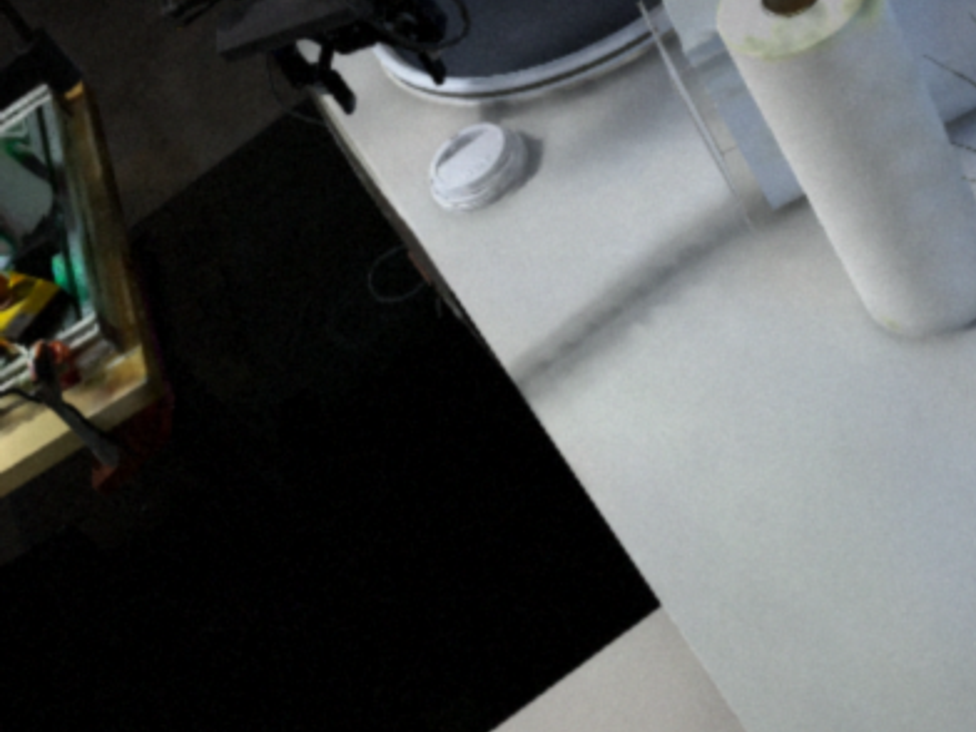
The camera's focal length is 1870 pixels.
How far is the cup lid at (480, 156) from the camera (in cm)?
164.8
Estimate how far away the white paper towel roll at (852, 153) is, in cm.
120.6
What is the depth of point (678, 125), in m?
1.578
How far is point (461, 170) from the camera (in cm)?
163.2
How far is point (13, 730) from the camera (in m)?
2.368
